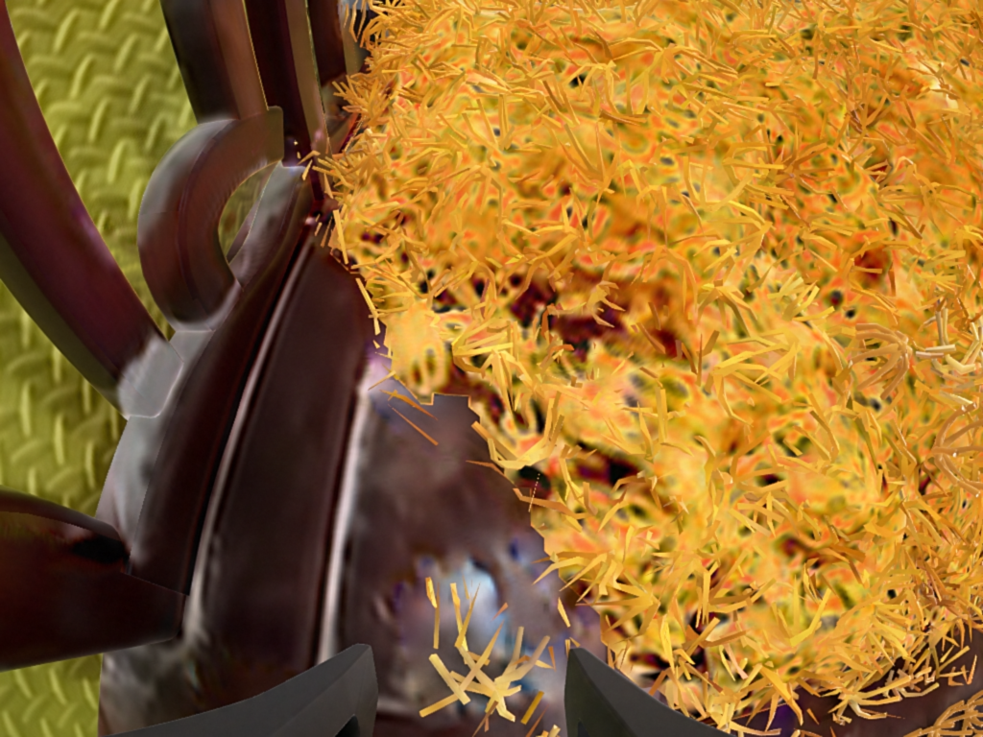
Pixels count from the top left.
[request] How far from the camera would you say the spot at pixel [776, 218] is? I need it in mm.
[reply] 137 mm
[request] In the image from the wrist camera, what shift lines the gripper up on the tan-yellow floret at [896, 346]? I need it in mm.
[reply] 113 mm right, 63 mm up
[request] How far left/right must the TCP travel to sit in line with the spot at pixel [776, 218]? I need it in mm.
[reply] 105 mm right
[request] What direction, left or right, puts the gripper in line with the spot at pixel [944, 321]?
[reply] right
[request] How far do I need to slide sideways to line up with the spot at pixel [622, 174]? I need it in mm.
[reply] 45 mm right
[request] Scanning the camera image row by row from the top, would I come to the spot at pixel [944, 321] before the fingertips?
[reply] yes
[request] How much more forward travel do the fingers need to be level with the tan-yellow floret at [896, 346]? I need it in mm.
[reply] 21 mm
